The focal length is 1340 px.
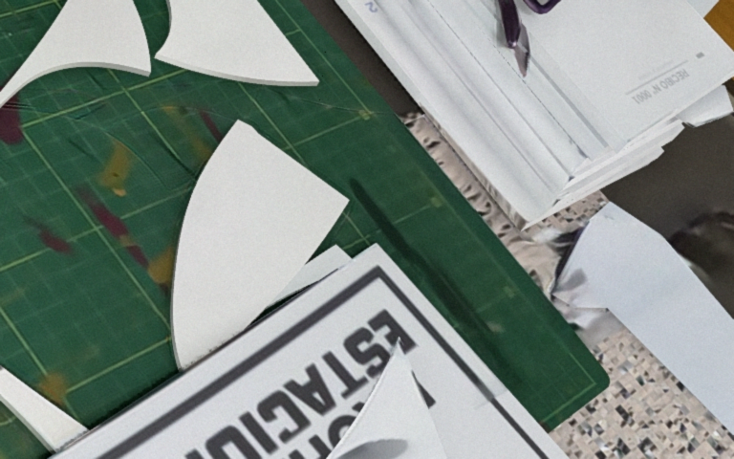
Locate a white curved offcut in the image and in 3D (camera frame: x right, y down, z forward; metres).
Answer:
(261, 202), at (-0.041, -0.011, 0.522)

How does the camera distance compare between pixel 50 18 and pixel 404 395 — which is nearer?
pixel 404 395

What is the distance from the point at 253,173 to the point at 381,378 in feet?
0.322

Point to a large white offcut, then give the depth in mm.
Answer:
[199,41], 558 mm

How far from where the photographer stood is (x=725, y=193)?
66.4cm

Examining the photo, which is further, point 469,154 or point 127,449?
point 469,154

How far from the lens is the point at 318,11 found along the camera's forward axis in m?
0.611

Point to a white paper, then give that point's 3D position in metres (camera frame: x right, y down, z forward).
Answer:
[658, 304], at (0.129, 0.033, 0.590)

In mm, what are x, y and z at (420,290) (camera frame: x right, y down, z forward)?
(21, 24, 537)

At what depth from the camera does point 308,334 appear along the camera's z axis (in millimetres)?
494

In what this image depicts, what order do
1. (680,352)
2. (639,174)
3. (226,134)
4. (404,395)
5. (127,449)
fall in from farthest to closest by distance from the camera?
(639,174), (680,352), (226,134), (404,395), (127,449)

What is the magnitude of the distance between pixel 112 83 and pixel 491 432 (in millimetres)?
202

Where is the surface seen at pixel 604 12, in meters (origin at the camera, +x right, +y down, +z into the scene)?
(0.106, -0.097, 0.597)

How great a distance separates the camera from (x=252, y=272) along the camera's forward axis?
501 millimetres

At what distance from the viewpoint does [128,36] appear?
54.2cm

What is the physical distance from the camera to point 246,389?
18.40 inches

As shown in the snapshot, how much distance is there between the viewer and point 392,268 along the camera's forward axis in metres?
0.532

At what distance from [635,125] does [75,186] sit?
9.13 inches

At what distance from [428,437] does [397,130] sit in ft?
0.499

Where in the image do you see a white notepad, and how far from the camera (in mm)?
(419, 39), 600 mm

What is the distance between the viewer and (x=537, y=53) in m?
0.567
